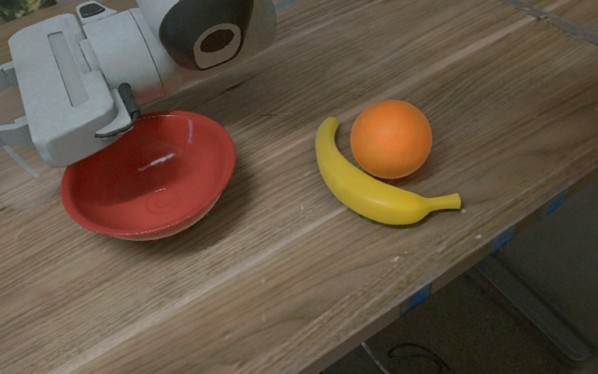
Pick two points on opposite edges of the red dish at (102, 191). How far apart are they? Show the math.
Actual size ~ 16.0 cm
Opposite edges: (84, 227), (225, 128)
Size in pixels = sqrt((225 - 84)**2 + (227 - 128)**2) = 172 px
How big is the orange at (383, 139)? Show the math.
Actual size ~ 7.6 cm
Opposite edges: (350, 139), (432, 139)
Size in pixels = 432 - 350 = 82 px
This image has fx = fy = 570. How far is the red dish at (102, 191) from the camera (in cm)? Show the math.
Distance from the camera = focal length * actual size / size in pixels = 570 * 16.0 / 172 = 53.0 cm
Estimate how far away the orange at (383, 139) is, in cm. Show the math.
Distance from the camera = focal length * actual size / size in pixels = 570 * 7.6 / 82 = 52.8 cm
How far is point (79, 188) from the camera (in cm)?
54.5
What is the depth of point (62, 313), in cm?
49.7
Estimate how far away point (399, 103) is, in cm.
53.7
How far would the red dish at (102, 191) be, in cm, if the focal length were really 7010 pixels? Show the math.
Distance from the camera = focal length * actual size / size in pixels = 7010 * 16.0 / 172 = 652.1 cm
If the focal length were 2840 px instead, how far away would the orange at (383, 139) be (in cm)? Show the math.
Distance from the camera = focal length * actual size / size in pixels = 2840 * 7.6 / 82 = 263.2 cm
